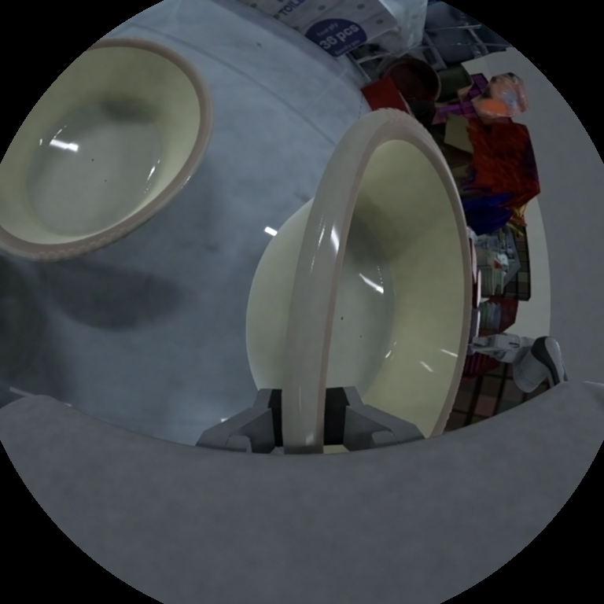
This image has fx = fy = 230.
what depth is the surface at [381, 256] at
A: 0.17m
B: 0.32m
C: 0.60m
Answer: B: 0.32m
what depth is the surface at [523, 351] at
A: 0.72m
B: 0.43m
Answer: B: 0.43m
what depth is the surface at [83, 190] at
A: 0.07m
B: 0.13m
C: 0.04m
D: 0.21m
Answer: D: 0.21m
what depth is the surface at [205, 231] at
A: 0.53m
B: 0.37m
Answer: B: 0.37m
what depth is the surface at [262, 104] at
A: 0.41m
B: 0.58m
C: 1.13m
D: 0.81m
Answer: A: 0.41m
